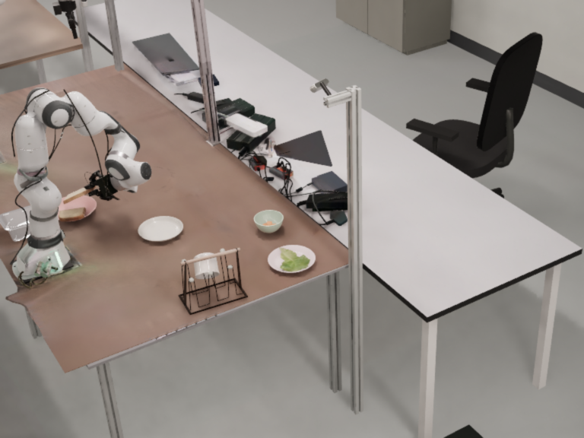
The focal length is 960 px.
Input: Report the point-to-point distance between the white plate at (151,226) and the cup rack at (190,261).
Output: 0.60m.
Input: Can you tell me which is farther away, the white rectangular box at (238,119) or the bread slice at (71,214)?
Output: The white rectangular box.
Input: The power supply at (236,143) is how far from the camera?
Output: 4.54m.
Input: How far away from the viewer does point (193,185) sit?
Output: 4.29m.
Input: What depth does the camera see the cup rack at (190,261) at?
Output: 3.46m.
Input: Estimate how far from the lens the green bowl at (260,217) is.
Output: 3.96m.
Input: From the camera, how far is the white plate at (151,226)?
Output: 4.01m.
